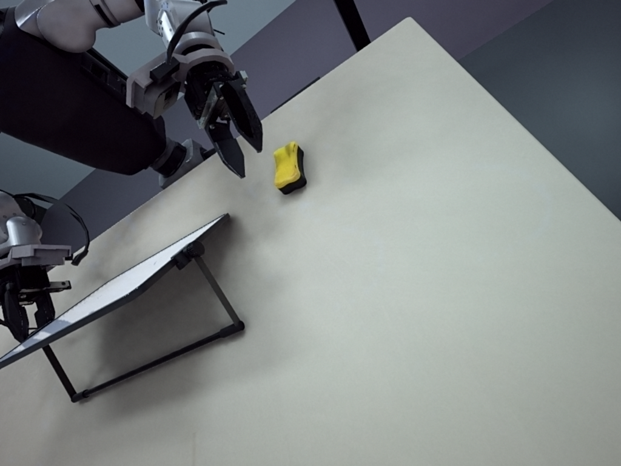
How much extra distance from the camera does the point at x=250, y=205 have compared with the point at x=314, y=440? Tell me briefly.
Answer: About 0.182 m further away.
The point at x=315, y=74 further away than the whiteboard @ x=124, y=288? Return a boolean.
Answer: true
I want to know how far the point at x=494, y=428 is from the camera. Tell me briefly.
Answer: About 0.194 m.
